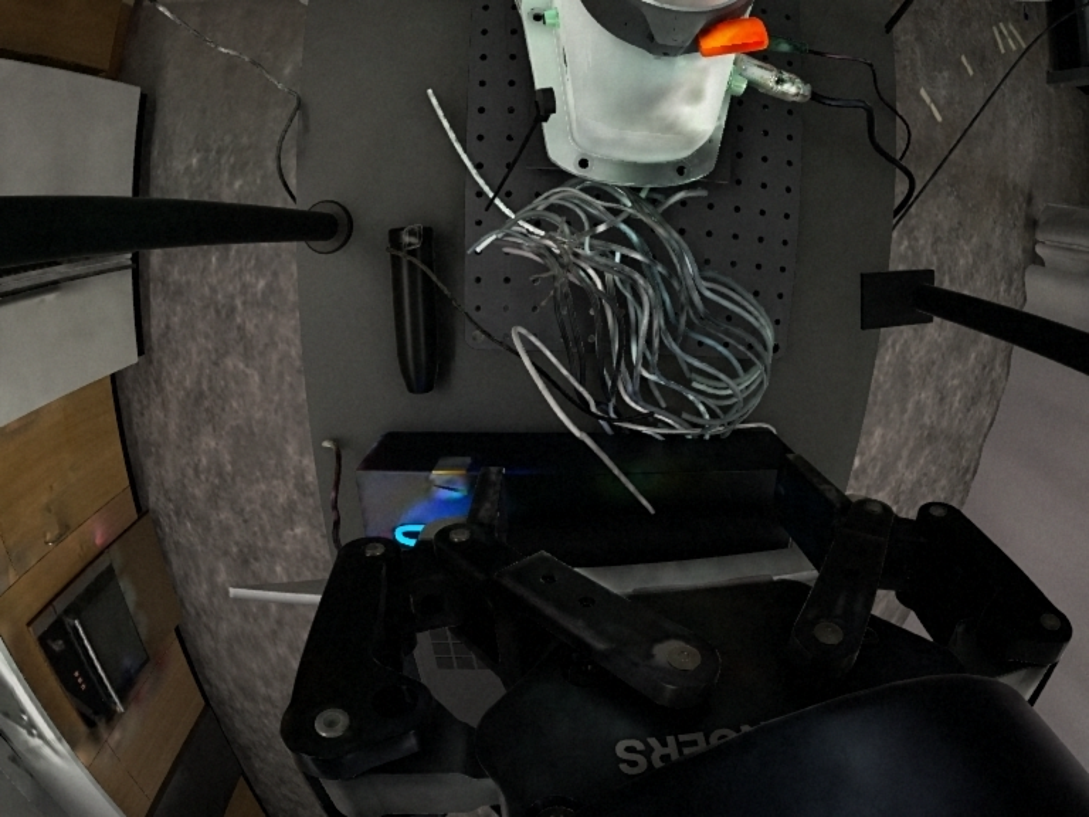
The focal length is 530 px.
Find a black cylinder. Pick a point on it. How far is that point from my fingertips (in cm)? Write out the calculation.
Where the fingertips would meet: at (638, 474), depth ≈ 17.1 cm
Black cylinder: at (404, 278), depth ≈ 42.6 cm
Ahead = object depth − fingertip depth = 42.6 − 17.1 = 25.5 cm
Right of the fingertips ≈ -14.9 cm
Down from the fingertips ≈ -13.1 cm
Straight-line distance = √(ahead² + right² + down²) = √(25.5² + (-14.9)² + (-13.1)²) = 32.3 cm
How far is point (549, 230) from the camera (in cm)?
43.7
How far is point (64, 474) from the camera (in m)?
1.10
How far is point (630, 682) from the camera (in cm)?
6.9
